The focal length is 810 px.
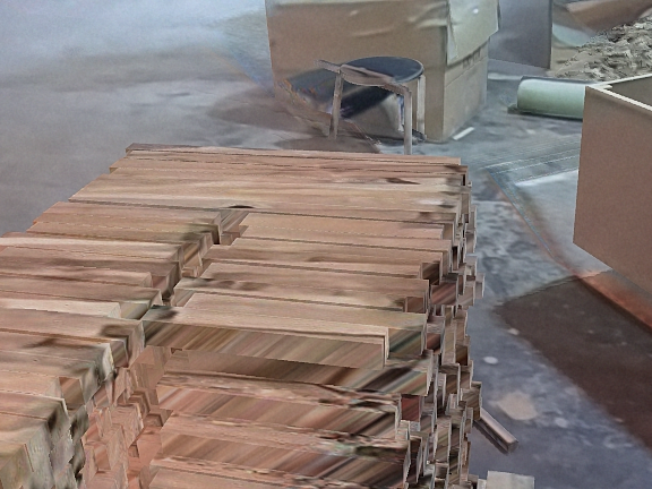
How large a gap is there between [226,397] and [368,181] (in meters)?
0.36

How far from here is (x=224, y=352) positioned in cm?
72.6

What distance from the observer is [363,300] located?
739 millimetres

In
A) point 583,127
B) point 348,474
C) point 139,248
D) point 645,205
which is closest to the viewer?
point 348,474

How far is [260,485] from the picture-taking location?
0.71 metres

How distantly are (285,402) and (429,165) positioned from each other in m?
0.42

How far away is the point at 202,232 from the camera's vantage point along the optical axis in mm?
889

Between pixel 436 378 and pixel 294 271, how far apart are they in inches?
6.80

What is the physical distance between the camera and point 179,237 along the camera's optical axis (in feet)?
2.89

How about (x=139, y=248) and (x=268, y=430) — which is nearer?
(x=268, y=430)

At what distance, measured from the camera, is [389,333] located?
0.70 m

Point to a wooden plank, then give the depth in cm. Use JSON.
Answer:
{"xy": [221, 326], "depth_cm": 71.7}

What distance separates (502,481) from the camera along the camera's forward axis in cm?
132.3

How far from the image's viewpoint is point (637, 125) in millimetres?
1772

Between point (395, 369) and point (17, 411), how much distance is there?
0.30m

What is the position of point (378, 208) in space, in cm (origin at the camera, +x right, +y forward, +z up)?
(5.9, 91.1, 4.0)

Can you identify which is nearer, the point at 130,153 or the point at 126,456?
the point at 126,456

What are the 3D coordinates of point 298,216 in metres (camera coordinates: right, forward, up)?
(-0.031, 0.910, 0.031)
